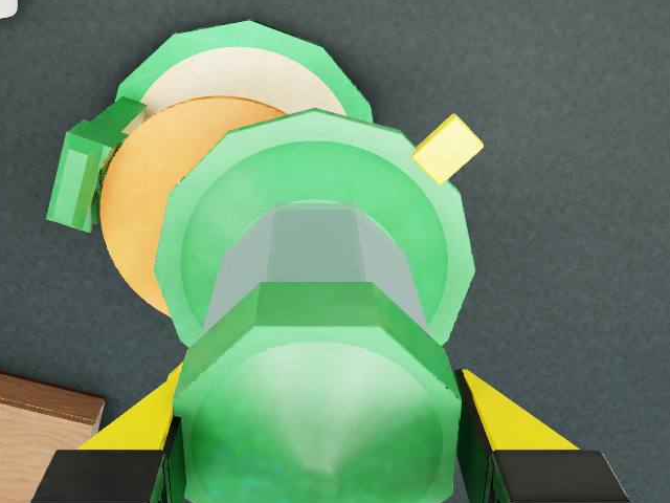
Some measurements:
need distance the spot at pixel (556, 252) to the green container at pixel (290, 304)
Close to 30.9 centimeters.
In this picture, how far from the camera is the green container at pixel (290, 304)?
15.3 centimeters, roughly.
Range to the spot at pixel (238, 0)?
I'd say 36.5 centimeters.
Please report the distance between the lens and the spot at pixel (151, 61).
The camera is 36.7 centimeters from the spot at pixel (151, 61).
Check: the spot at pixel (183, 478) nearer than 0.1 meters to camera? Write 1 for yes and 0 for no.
0
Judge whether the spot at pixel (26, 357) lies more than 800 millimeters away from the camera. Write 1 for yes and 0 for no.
0
